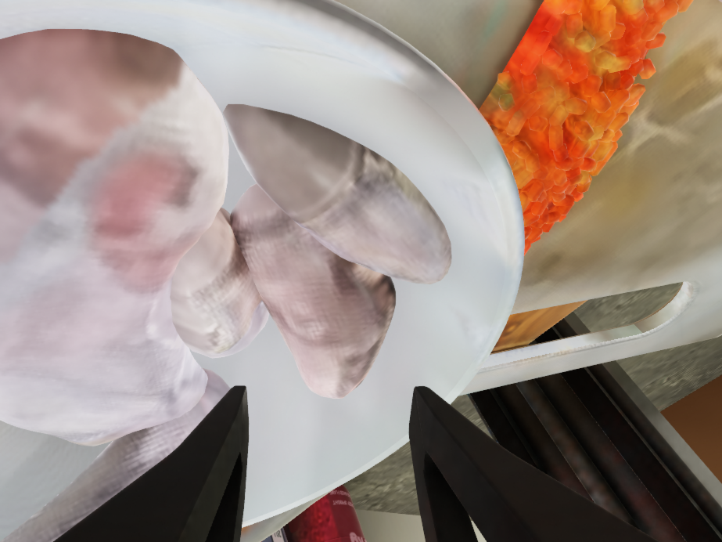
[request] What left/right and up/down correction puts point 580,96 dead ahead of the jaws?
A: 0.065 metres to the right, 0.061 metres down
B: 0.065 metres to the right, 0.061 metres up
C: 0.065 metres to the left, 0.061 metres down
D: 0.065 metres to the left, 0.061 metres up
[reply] B
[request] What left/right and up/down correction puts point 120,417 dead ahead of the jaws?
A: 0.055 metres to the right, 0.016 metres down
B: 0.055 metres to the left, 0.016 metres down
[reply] B
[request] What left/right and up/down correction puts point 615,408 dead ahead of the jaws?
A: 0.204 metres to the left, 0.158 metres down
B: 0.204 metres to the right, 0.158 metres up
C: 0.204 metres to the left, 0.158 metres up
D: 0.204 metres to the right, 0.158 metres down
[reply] D
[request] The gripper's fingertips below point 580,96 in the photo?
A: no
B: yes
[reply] B
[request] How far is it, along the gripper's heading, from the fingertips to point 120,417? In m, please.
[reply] 0.014 metres.
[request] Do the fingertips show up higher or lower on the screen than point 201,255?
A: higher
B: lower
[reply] B
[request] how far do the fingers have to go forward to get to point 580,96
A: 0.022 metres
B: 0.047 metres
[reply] B
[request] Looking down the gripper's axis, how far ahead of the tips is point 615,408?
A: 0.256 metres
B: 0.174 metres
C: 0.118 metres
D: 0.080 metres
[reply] B
